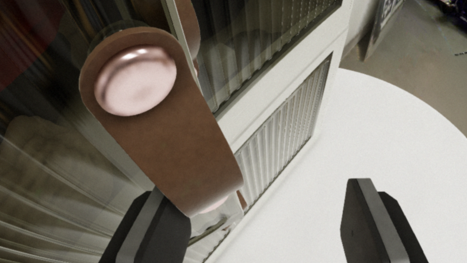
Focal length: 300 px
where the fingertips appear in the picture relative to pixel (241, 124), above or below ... below
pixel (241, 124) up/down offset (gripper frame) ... down 1.4 inches
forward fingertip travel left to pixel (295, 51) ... 7.3 inches
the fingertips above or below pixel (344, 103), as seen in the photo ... below
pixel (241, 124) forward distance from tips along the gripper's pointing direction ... 6.2 inches
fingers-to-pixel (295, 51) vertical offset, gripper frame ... up 0.8 inches
